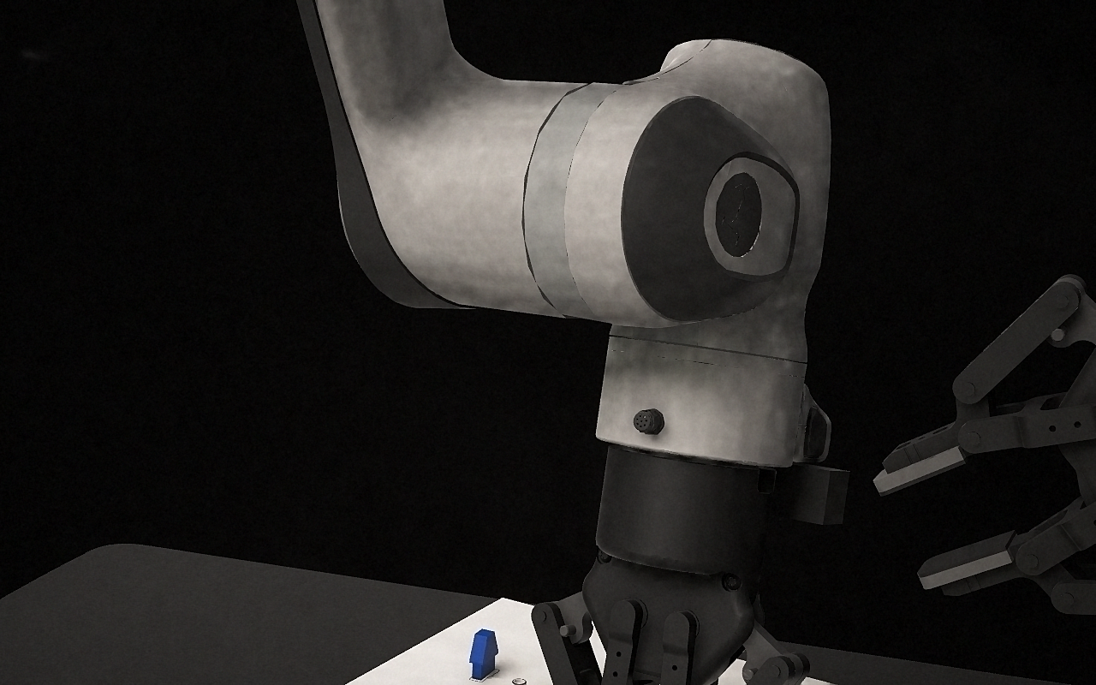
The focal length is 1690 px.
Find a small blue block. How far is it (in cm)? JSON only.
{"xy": [484, 661], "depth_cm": 101.5}
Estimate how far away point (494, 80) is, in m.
0.703
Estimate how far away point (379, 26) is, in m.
0.654
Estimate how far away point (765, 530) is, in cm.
74.0
